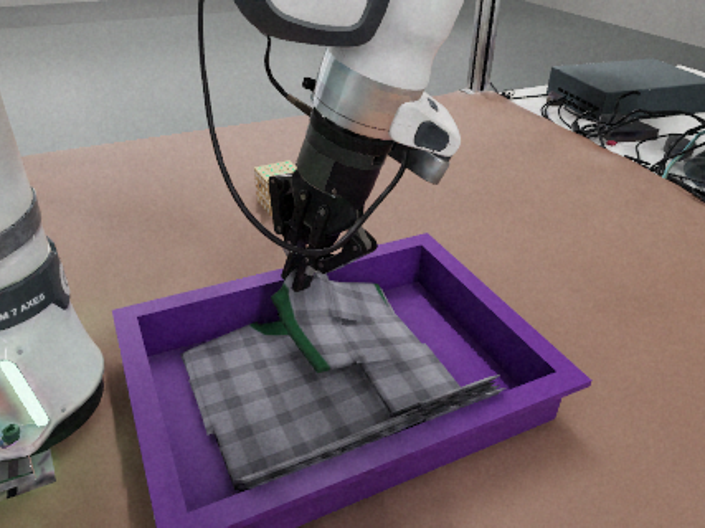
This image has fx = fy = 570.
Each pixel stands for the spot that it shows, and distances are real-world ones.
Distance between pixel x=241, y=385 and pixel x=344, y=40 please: 343 mm
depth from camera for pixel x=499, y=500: 489 mm
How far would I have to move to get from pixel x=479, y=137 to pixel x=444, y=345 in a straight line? 645 mm
